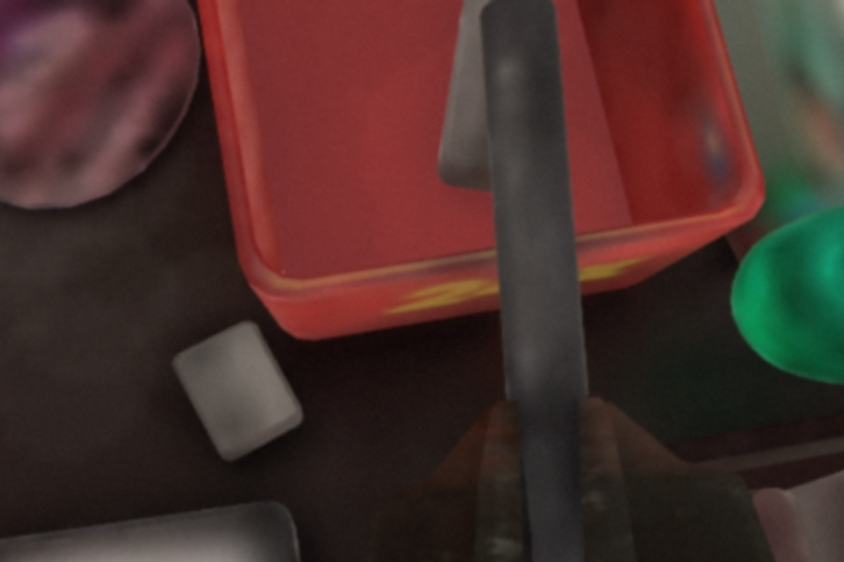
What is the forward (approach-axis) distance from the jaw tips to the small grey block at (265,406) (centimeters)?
6 cm

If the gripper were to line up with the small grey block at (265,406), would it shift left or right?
Left

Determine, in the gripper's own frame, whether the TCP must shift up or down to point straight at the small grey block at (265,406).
Down

